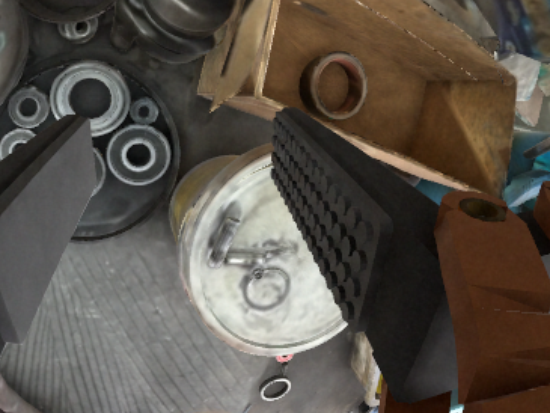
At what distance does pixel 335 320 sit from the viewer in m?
0.209

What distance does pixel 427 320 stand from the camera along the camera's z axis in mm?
42

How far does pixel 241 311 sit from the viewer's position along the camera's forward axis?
0.184m

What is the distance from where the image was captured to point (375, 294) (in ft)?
0.179

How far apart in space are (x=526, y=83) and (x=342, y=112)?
0.149 m

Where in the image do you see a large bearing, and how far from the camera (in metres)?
(61,94), 0.198 metres

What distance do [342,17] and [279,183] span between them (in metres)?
0.190

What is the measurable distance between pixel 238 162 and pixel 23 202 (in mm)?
120

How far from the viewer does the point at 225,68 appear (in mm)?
172

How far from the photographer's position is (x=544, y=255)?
0.040 m

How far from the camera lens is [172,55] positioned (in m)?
0.206

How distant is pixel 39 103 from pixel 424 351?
235 millimetres

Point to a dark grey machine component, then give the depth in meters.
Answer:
(186,11), 0.181 meters

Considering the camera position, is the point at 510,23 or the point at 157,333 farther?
the point at 157,333

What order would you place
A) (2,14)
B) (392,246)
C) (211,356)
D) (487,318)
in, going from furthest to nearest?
(211,356) → (2,14) → (392,246) → (487,318)

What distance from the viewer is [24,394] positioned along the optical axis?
267mm

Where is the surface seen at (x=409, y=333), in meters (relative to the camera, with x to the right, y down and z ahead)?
(0.017, 0.016, 0.046)

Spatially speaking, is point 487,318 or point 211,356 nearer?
point 487,318

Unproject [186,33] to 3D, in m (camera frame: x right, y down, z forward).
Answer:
(-0.046, -0.093, 0.189)
